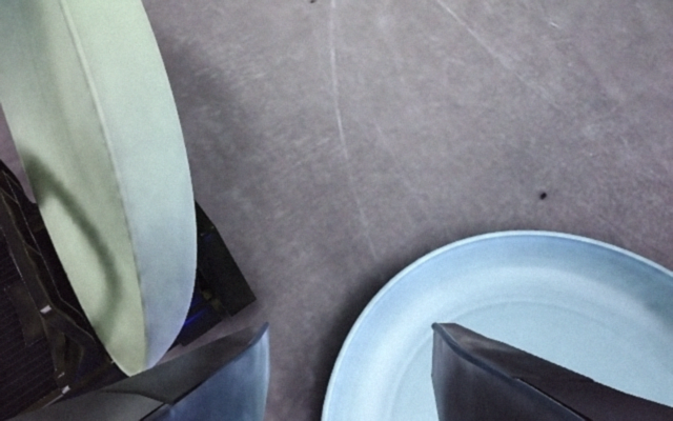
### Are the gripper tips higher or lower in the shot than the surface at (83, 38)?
lower

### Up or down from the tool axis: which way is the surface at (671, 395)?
down

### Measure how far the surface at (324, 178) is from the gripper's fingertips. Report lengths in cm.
around 20.1 cm

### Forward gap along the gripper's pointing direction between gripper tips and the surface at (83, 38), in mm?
around 15 mm

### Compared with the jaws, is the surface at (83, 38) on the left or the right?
left

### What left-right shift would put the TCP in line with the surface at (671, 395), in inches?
5.8 in to the right

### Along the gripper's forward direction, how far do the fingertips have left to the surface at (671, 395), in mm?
around 111 mm

